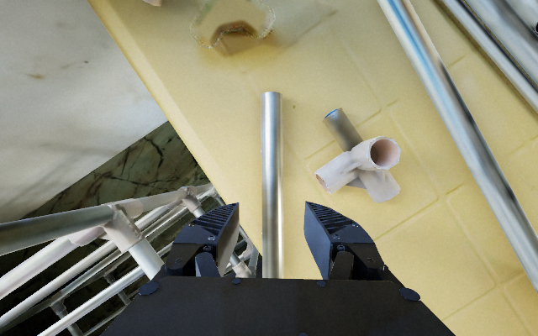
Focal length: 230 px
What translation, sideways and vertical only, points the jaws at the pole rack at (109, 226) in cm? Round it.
left 18 cm, down 4 cm
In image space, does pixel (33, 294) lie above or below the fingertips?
below
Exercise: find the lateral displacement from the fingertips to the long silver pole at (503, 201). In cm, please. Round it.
right 22 cm
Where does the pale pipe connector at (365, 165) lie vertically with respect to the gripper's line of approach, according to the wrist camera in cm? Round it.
up 4 cm
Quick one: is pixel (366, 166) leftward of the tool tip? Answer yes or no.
no
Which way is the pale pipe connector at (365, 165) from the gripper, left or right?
right
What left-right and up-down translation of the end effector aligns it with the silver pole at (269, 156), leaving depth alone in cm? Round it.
left 0 cm, up 4 cm
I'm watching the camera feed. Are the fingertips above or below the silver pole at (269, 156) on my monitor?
below
